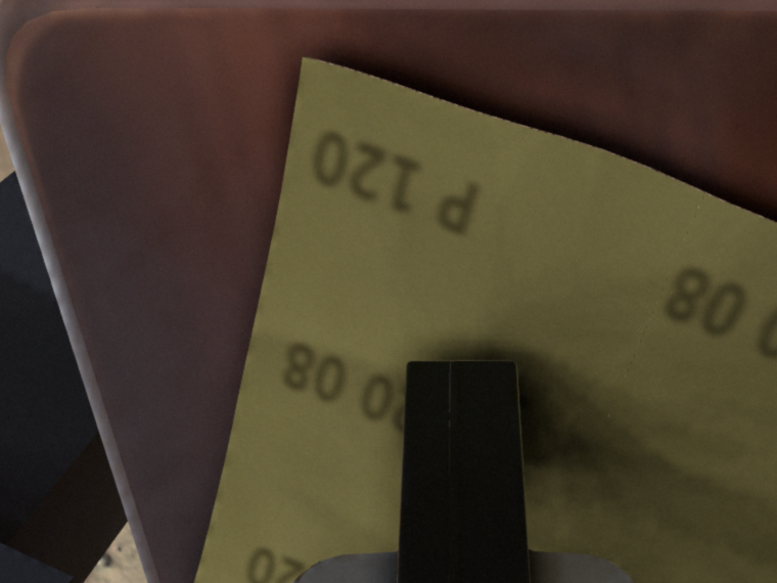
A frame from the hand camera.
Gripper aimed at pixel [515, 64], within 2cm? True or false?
False.
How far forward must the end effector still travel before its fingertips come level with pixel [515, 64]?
About 5mm.
